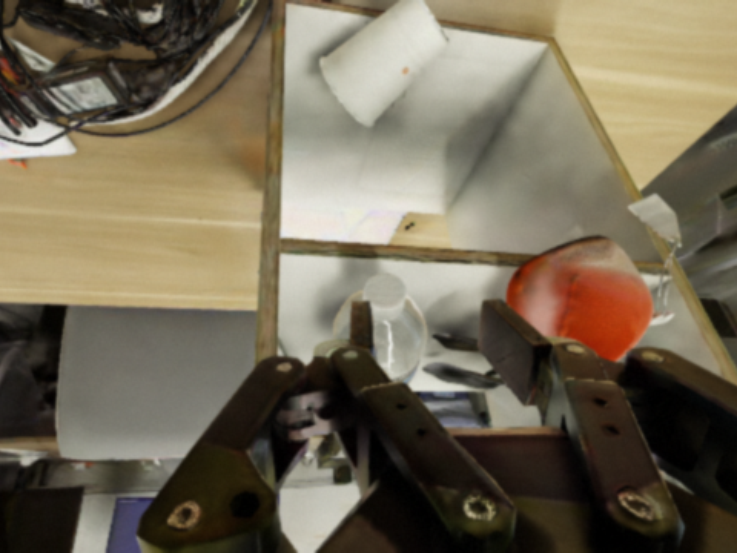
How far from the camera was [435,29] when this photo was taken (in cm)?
40.2

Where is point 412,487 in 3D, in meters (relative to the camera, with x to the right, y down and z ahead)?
(0.008, 0.039, 0.080)

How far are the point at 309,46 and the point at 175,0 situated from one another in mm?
137

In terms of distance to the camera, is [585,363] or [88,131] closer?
[585,363]

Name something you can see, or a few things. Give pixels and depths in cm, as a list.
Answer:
- white paper cup [406, 25]: 40.1 cm

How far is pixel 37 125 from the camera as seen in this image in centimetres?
51.2

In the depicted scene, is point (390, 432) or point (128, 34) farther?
point (128, 34)

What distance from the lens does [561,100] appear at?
0.47 metres

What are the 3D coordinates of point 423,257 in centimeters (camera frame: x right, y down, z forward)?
(3.5, -1.3, 29.2)

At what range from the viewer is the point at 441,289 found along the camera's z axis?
324mm

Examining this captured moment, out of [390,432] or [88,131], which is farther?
[88,131]

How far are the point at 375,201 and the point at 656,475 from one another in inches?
24.75

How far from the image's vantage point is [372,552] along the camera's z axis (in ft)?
0.23

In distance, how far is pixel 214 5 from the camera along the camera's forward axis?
415mm

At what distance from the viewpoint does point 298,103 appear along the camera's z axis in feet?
1.70

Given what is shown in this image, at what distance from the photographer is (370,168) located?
620mm

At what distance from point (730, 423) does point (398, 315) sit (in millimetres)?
169

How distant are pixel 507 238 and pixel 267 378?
48.5 cm
